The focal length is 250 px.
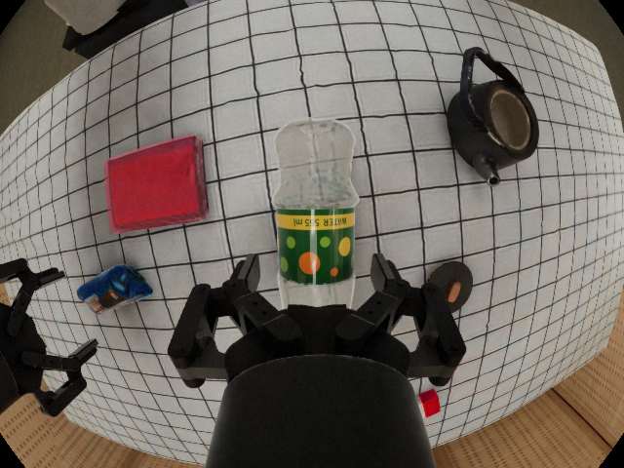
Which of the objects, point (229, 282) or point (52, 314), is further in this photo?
point (52, 314)

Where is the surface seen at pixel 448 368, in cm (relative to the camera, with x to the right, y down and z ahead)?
(6.3, 6.1, 9.4)

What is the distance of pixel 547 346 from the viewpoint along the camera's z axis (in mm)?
267

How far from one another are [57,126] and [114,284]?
0.27 meters

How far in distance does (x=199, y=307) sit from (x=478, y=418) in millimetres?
466

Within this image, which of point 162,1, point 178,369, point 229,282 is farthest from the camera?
point 162,1

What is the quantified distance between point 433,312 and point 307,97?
0.690 ft

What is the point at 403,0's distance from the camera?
19.8 cm

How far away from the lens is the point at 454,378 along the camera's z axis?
0.27 meters

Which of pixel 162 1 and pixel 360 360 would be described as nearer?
pixel 360 360

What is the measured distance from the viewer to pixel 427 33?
0.673 ft

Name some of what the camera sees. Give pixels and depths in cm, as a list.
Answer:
- black kettle (502, 120): 21.5 cm
- red flat case (179, 185): 21.6 cm
- blue snack packet (129, 290): 22.3 cm
- clear plastic bottle (321, 203): 16.5 cm

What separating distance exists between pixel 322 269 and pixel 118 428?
1.788 feet

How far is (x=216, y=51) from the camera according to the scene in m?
0.21

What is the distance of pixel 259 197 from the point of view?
23.3 centimetres

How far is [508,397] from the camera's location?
28.0 centimetres

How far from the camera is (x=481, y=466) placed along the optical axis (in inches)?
13.99

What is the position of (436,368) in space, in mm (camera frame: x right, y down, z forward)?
(57, 61, 96)
